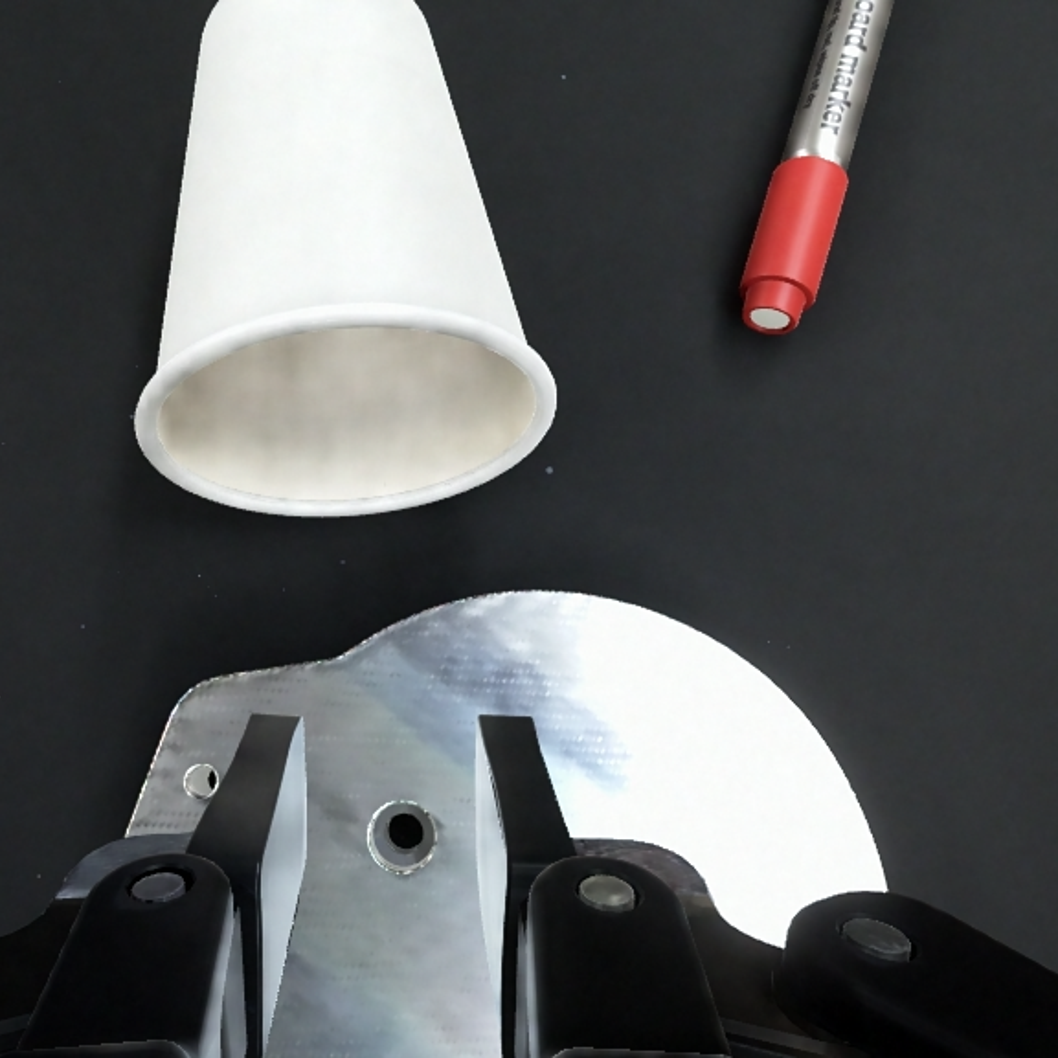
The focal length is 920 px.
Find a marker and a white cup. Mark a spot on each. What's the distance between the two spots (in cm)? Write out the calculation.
Marker: pixel (862, 37), depth ≈ 24.8 cm
White cup: pixel (377, 342), depth ≈ 24.8 cm
Gap in the image plane ≈ 15.4 cm
Depth gap = 24.8 - 24.8 = 0.0 cm
Distance = √(gap in the image plane² + depth gap²) = √(15.4² + 0.0²) = 15.4 cm
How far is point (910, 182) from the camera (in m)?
0.257
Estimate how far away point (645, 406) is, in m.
0.244
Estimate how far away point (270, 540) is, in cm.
24.0
